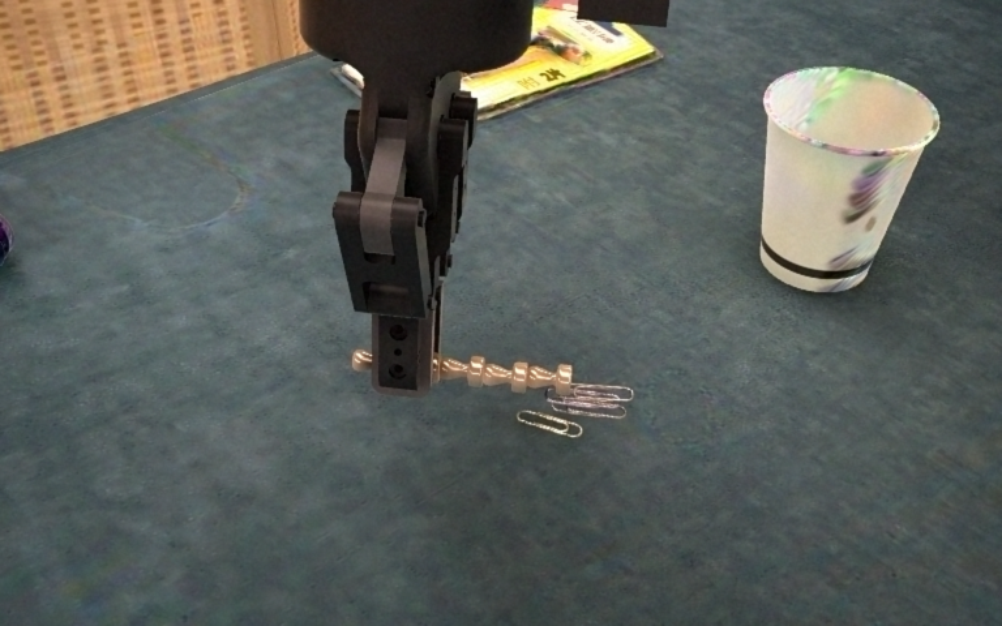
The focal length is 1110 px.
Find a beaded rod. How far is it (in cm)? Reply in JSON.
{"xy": [513, 377], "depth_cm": 41.0}
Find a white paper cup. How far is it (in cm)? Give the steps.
Location: (850, 176)
Edges: (847, 289), (852, 67)
Size in pixels = √((852 − 847)² + (289 − 67)²) = 222 px
True size ≈ 10.6 cm
Depth = focal length × true size / size in pixels = 1110 × 10.6 / 222 = 53.0 cm
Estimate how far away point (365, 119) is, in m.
0.335
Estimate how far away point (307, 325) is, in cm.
51.8
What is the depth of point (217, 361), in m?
0.498
